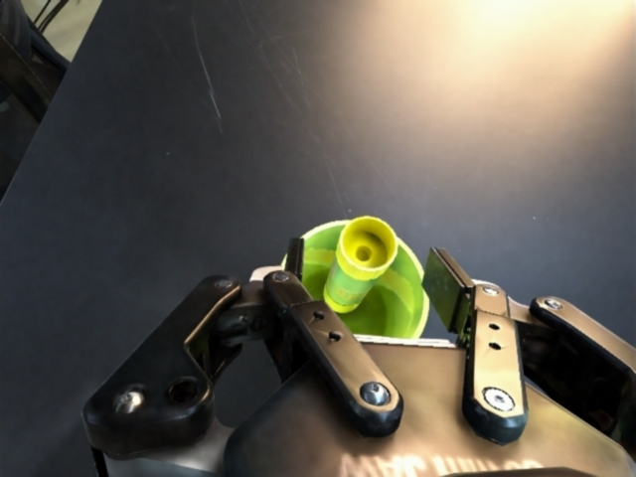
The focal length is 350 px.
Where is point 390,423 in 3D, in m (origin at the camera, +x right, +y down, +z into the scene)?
(0.014, 0.035, 0.067)

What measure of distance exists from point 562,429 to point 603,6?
60.4cm

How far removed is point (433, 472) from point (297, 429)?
2.6 cm

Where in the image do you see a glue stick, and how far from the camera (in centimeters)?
[348, 268], 17.8 centimeters

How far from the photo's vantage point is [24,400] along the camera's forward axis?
9.82 inches

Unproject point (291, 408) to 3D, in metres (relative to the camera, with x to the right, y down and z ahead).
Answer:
(-0.006, 0.036, 0.073)

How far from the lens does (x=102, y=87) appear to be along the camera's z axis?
0.359 metres

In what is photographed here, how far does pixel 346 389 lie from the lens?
71mm

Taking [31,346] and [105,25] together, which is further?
[105,25]

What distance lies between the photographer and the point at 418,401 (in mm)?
77

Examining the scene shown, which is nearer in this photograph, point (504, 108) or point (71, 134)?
point (71, 134)

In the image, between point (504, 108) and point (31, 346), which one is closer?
point (31, 346)

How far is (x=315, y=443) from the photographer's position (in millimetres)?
66

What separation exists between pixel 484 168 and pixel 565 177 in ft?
0.271

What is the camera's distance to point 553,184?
13.57 inches

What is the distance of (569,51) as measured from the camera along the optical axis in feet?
1.373

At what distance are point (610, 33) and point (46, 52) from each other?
94.5 cm

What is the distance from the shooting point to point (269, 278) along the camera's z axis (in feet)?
0.386
